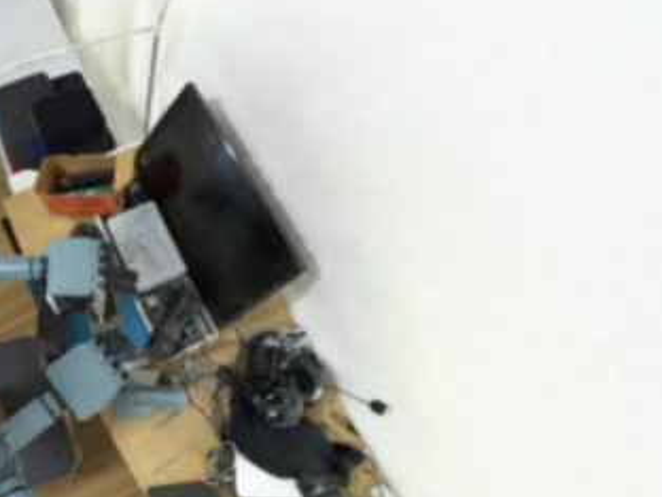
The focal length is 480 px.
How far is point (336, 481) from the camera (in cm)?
103.4
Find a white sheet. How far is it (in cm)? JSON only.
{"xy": [251, 478], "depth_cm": 98.1}
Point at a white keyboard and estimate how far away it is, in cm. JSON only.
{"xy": [160, 296], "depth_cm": 104.4}
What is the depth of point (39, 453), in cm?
129.1
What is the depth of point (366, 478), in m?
1.12
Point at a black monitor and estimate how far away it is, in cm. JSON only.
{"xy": [217, 234], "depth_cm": 98.9}
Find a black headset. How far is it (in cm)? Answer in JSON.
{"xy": [306, 381], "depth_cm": 104.2}
